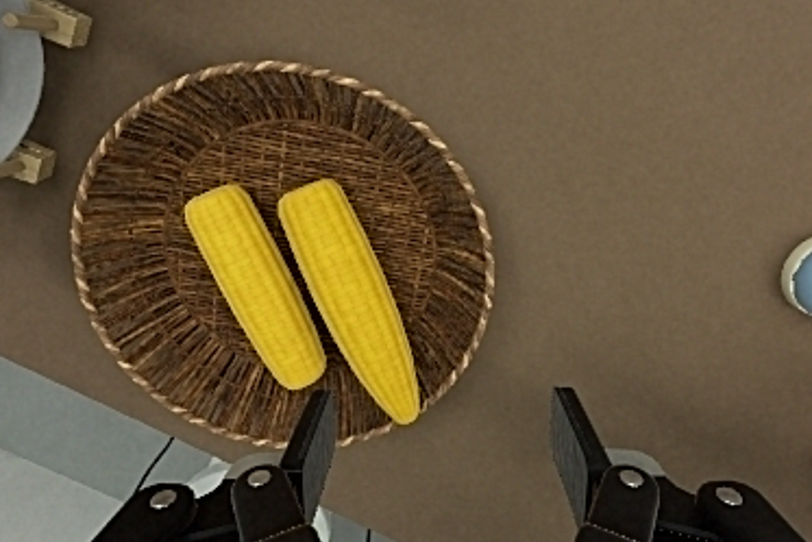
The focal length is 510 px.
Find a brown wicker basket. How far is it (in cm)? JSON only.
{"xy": [373, 168], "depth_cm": 35.9}
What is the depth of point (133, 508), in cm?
10.4
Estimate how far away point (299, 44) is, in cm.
33.6
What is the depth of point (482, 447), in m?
0.44
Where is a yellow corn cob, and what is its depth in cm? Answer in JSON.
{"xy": [349, 271], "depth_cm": 32.2}
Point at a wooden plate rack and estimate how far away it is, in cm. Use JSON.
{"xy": [51, 14], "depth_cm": 30.8}
